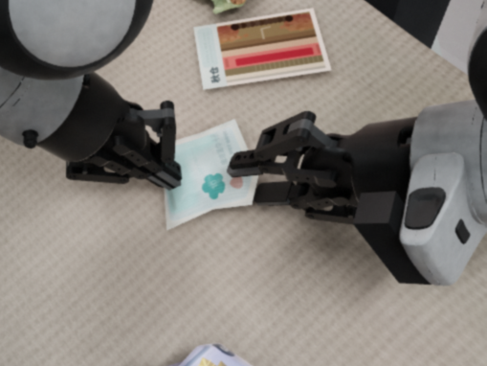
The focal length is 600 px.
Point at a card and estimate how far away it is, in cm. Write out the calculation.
Position in the image: (252, 44)
Opposite edges: (198, 58), (322, 39)
Apparent size = √((322 - 198)² + (58 - 39)²) = 125 px
True size ≈ 14.0 cm
Depth = focal length × true size / apparent size = 600 × 14.0 / 125 = 67.2 cm
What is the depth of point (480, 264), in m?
0.539
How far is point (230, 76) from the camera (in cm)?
65.2
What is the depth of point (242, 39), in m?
0.673
